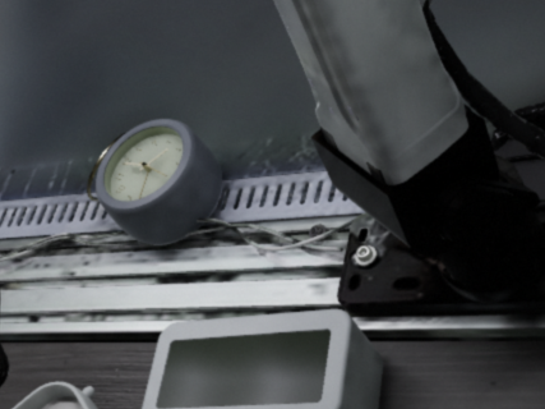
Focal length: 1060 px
What is the true 3D distance from the white digital timer at column 258, row 368 to the round grey clock at column 147, row 169? Report lengths in mm. Answer: 216 millimetres
Give an estimate of the distance between the point at column 126, row 24 and the point at column 397, row 55. Report lengths in mm. Answer: 534 millimetres
By how much does the camera's distance to the point at column 126, row 24 exceed its distance to the white digital timer at column 258, row 368? Report lengths in mm. Answer: 353 millimetres
